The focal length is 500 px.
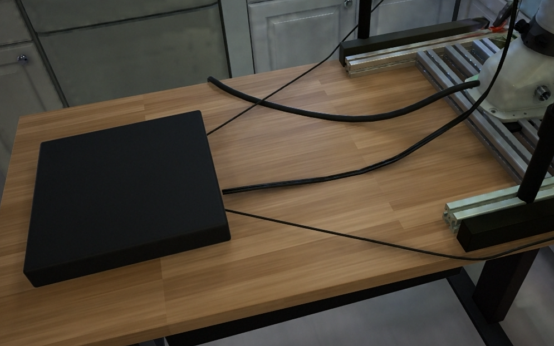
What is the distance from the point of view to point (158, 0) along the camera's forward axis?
154.7 centimetres

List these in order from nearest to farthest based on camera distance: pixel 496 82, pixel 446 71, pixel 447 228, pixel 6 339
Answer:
pixel 6 339 → pixel 447 228 → pixel 496 82 → pixel 446 71

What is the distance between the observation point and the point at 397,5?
177.9 centimetres

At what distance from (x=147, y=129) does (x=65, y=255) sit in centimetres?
30.8

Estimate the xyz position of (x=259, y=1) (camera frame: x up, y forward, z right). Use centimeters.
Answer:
(57.0, 165.4, -5.8)

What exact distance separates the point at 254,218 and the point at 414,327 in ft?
3.075

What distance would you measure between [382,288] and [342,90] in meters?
0.465

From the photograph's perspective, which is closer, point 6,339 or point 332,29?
point 6,339

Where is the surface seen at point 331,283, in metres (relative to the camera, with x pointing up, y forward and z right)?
(-0.169, 0.757, 0.083)

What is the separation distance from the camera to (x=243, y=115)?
42.11 inches

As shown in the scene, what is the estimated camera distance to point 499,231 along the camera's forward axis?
0.760 m

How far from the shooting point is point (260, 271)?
0.781 meters

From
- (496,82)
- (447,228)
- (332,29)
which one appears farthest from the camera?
(332,29)

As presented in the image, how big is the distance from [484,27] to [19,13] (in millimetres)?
1329

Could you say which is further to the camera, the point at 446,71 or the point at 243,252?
the point at 446,71

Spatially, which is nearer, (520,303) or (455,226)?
(455,226)

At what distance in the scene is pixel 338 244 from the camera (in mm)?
809

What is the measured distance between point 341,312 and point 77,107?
1019 mm

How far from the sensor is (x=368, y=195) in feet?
2.889

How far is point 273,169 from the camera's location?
944mm

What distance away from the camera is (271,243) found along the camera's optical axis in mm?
819

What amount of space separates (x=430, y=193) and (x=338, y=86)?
1.198ft

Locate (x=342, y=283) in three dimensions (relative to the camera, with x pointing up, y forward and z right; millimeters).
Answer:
(-169, 756, 100)
